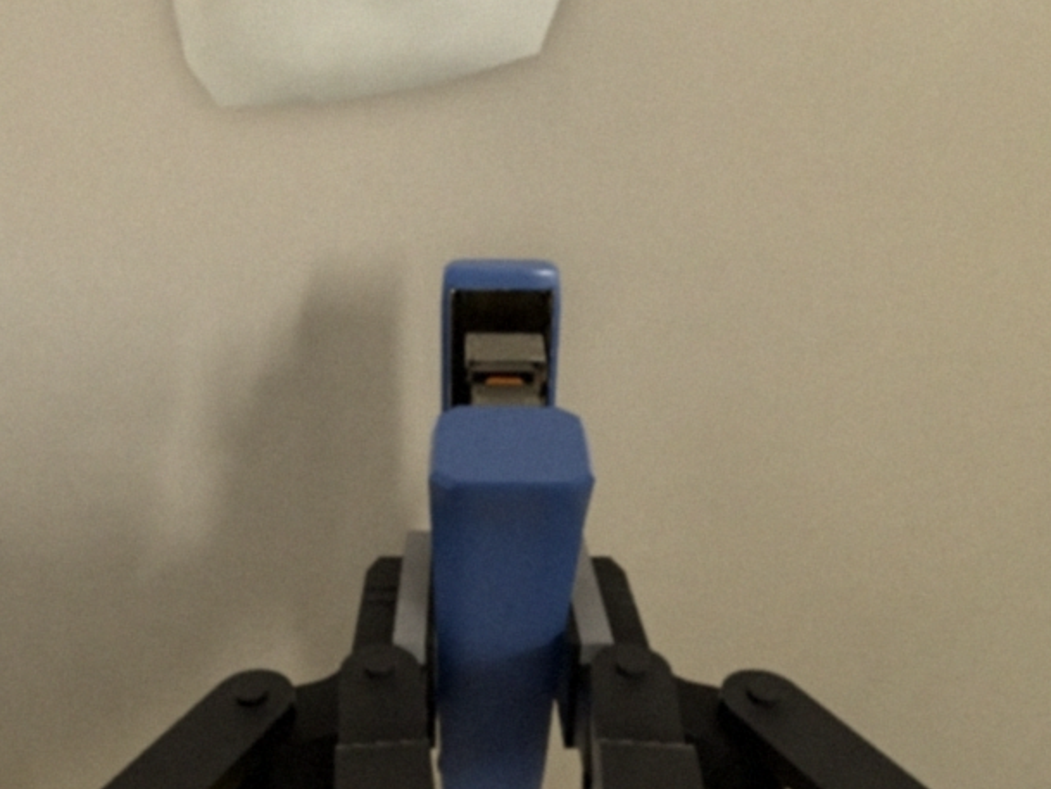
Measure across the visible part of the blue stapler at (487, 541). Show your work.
Physical size ≈ 2.1 cm
Endpoints: (431, 541), (581, 541)
Size in the image = 581 - 431 = 150 px
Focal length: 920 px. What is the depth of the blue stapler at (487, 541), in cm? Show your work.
Distance = focal length · physical size / size in the image = 920 · 2.1 / 150 = 12.9 cm
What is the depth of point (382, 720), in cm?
12.8
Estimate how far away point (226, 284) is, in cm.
21.8
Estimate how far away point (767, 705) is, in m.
0.130
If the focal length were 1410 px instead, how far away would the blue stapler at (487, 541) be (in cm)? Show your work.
Distance = focal length · physical size / size in the image = 1410 · 2.1 / 150 = 19.7 cm
